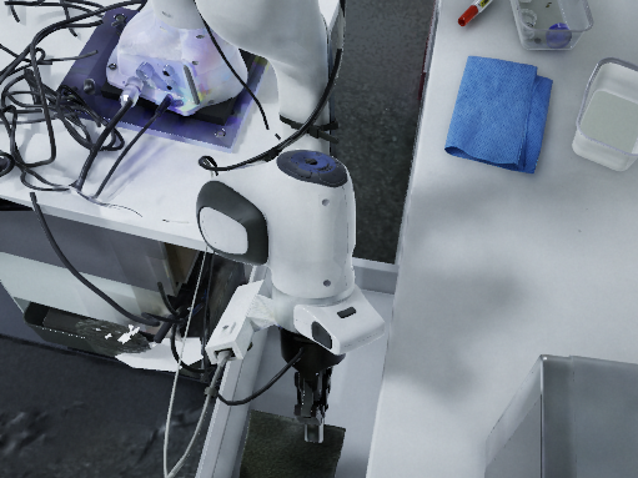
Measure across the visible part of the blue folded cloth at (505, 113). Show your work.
True size ≈ 13.5 cm
Endpoints: (455, 101), (545, 123)
Apparent size = sqrt((545 - 455)^2 + (123 - 101)^2) = 93 px
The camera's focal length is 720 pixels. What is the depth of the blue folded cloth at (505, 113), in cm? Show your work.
Depth = focal length * true size / apparent size = 720 * 13.5 / 93 = 104.5 cm
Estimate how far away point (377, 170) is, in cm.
211.7
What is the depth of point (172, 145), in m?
1.15
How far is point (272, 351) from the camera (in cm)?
104.9
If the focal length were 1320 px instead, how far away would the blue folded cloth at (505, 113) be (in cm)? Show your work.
Depth = focal length * true size / apparent size = 1320 * 13.5 / 93 = 191.6 cm
